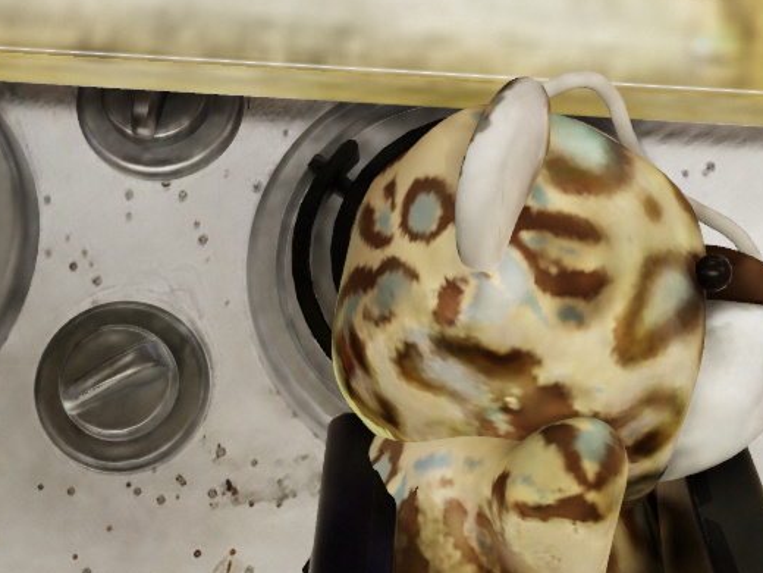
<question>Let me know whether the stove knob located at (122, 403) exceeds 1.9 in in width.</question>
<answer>No</answer>
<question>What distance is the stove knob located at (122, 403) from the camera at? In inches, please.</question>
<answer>15 in</answer>
